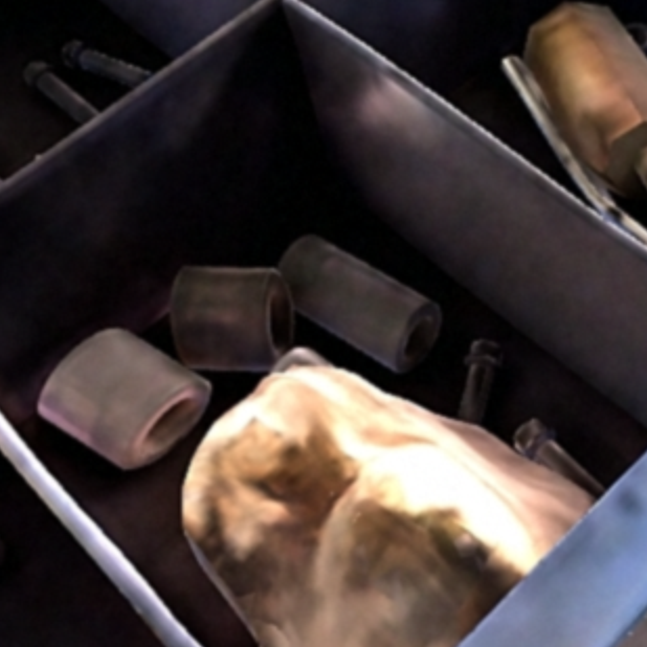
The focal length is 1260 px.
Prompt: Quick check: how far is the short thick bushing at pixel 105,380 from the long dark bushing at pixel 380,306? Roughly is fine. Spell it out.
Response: six centimetres

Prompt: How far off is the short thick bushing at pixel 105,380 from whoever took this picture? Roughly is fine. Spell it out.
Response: thirty centimetres

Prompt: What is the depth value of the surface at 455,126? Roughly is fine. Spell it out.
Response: twenty-six centimetres

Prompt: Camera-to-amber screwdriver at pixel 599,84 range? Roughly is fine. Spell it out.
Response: thirty centimetres

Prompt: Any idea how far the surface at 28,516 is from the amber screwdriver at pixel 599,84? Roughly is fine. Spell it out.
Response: sixteen centimetres

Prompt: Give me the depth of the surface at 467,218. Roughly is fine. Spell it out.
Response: twenty-eight centimetres

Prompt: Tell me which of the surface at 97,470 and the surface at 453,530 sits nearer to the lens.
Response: the surface at 453,530

